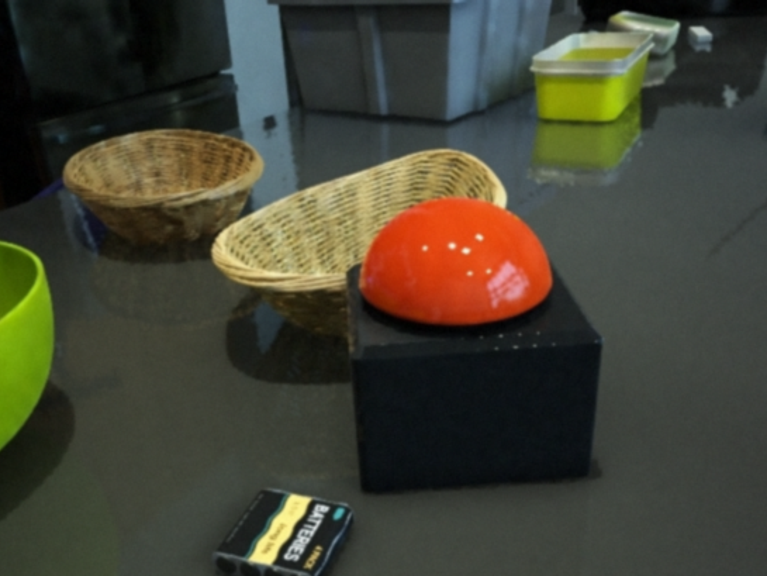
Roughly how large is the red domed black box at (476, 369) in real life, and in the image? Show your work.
Actual span ≈ 12.7 cm
Edge pixels: (464, 197), (485, 484)
Span in the image = √((485 - 464)² + (484 - 197)²) = 288 px
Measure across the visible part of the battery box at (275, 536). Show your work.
Actual span ≈ 4.4 cm
Edge pixels: (233, 525), (336, 552)
Span in the image = √((336 - 233)² + (552 - 525)²) = 106 px
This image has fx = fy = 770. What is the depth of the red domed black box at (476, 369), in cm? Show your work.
Depth = focal length × actual span / span in the image = 770 × 12.7 / 288 = 34.0 cm
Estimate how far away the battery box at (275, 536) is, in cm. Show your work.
Depth = focal length × actual span / span in the image = 770 × 4.4 / 106 = 32.0 cm
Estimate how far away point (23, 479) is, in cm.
37.9
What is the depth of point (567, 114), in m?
0.934
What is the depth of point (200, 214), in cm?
61.5
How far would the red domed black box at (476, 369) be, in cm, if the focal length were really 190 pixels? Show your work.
Depth = focal length × actual span / span in the image = 190 × 12.7 / 288 = 8.4 cm
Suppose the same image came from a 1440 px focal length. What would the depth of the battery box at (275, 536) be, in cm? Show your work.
Depth = focal length × actual span / span in the image = 1440 × 4.4 / 106 = 59.8 cm
